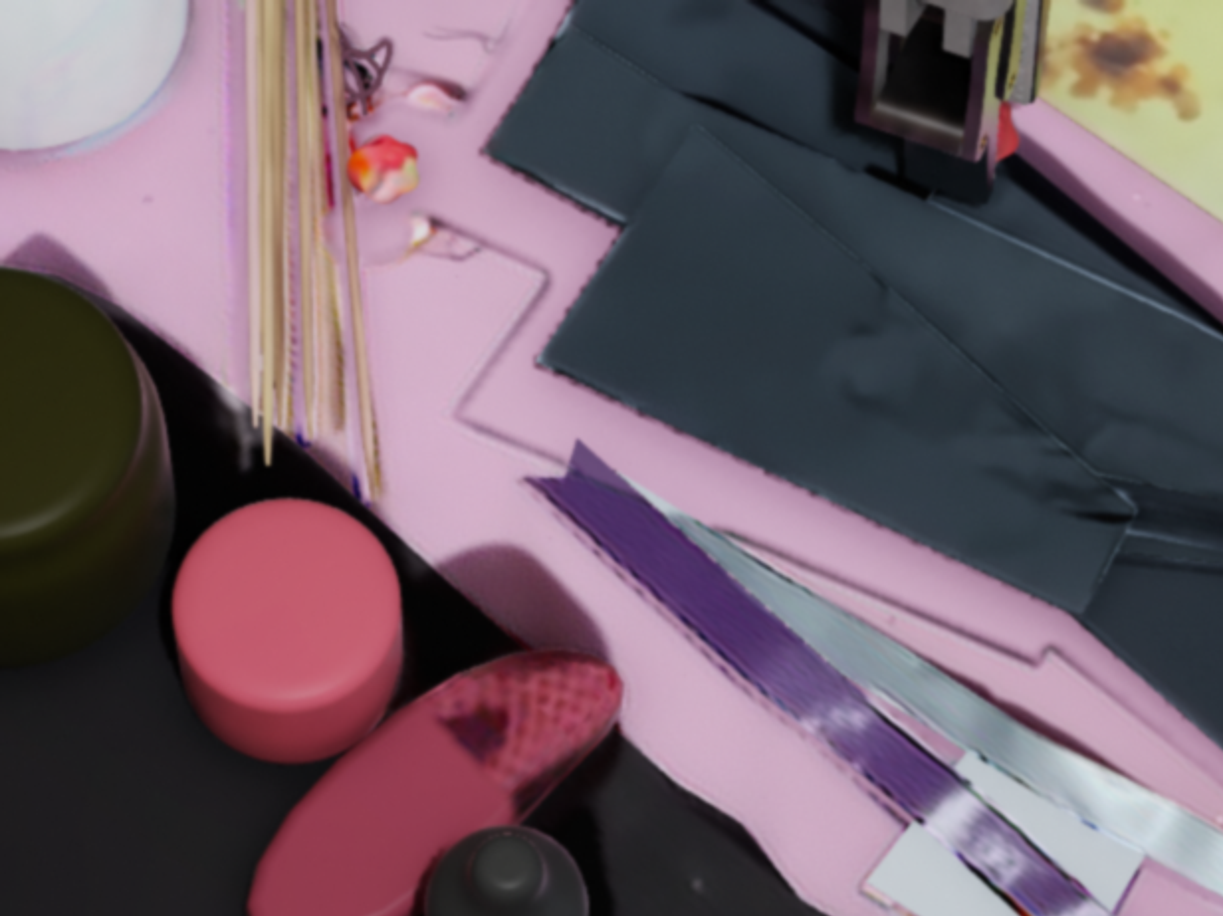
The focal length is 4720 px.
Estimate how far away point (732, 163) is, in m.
1.282
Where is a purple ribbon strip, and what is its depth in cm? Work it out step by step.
Pixel: (851, 718)
Edge pixels: (816, 737), (858, 689)
Size in the image = sqrt((858 - 816)^2 + (737 - 689)^2) = 64 px
Real size ≈ 1.7 cm
Distance from the camera = focal length * real size / size in the image = 4720 * 1.7 / 64 = 125.4 cm
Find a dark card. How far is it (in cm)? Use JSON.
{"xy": [571, 117], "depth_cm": 128.8}
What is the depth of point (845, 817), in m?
1.242
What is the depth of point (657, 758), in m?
1.245
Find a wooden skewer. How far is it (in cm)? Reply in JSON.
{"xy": [278, 304], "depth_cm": 128.6}
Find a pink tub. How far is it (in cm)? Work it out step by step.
Pixel: (258, 619)
Edge pixels: (279, 499), (297, 764)
Size in the image = sqrt((297 - 279)^2 + (764 - 499)^2) = 266 px
Real size ≈ 7.0 cm
Distance from the camera = focal length * real size / size in the image = 4720 * 7.0 / 266 = 124.2 cm
